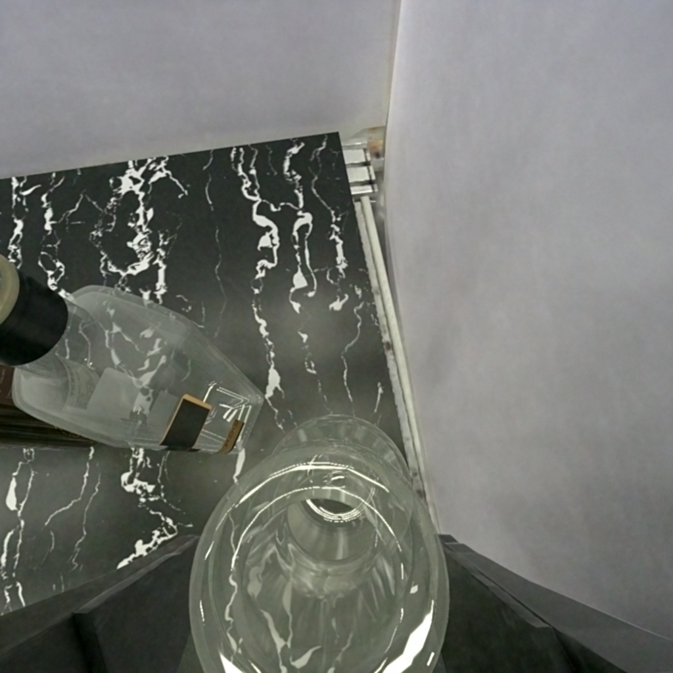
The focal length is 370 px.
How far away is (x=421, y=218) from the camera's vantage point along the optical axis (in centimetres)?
25.2

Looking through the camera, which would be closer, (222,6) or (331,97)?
(222,6)

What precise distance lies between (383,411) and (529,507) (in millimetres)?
219

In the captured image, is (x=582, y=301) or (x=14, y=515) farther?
(x=14, y=515)

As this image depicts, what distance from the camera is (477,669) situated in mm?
67

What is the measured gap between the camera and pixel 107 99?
37.6 cm

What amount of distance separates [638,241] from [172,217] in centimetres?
44.2

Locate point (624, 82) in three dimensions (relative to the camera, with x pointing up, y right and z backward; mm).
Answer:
(47, 54, -69)

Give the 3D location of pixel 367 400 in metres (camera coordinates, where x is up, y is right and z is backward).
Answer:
(-0.061, 0.030, -0.347)

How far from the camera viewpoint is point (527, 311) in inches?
4.48

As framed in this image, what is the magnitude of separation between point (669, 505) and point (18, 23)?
495mm

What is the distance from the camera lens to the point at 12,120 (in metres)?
0.379

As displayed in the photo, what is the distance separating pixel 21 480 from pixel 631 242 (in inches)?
17.68

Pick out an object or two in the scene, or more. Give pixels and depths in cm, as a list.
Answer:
- clear liquor bottle (169,402): 17.3 cm
- clear glass bottle (352,597): 5.9 cm

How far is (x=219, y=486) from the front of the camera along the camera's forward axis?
0.324 m

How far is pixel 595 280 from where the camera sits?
3.20 inches

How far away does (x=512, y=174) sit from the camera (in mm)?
116
